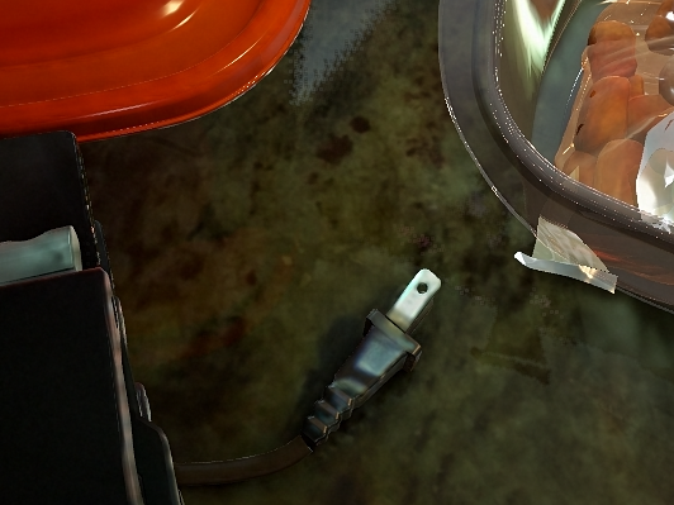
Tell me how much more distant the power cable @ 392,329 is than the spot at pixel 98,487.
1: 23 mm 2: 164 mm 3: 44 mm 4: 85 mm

2

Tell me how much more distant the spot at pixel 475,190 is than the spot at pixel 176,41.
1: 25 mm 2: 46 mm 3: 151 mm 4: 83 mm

4

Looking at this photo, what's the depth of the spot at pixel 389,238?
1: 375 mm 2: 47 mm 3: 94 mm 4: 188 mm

1

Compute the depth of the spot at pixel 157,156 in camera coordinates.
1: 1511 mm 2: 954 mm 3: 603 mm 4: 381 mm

4

